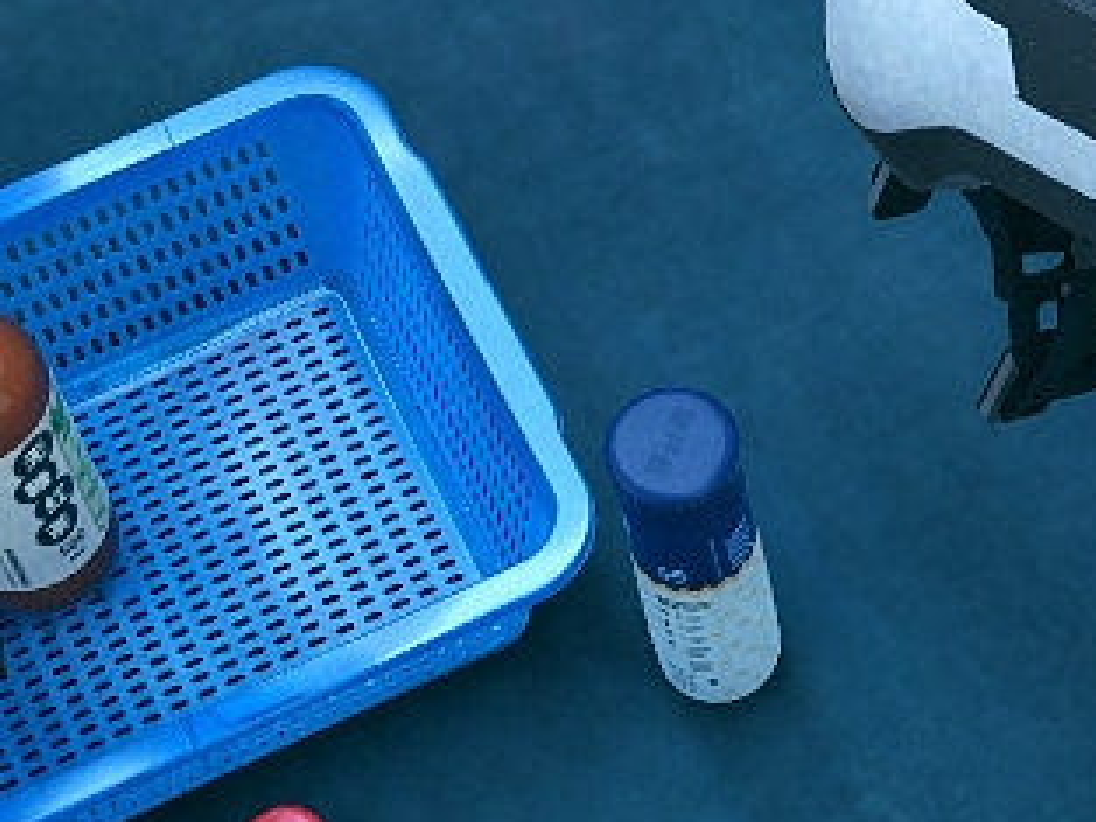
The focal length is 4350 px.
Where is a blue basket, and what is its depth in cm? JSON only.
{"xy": [369, 250], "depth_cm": 179.6}
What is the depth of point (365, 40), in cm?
190.7
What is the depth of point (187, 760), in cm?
162.3
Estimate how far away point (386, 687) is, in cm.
172.2
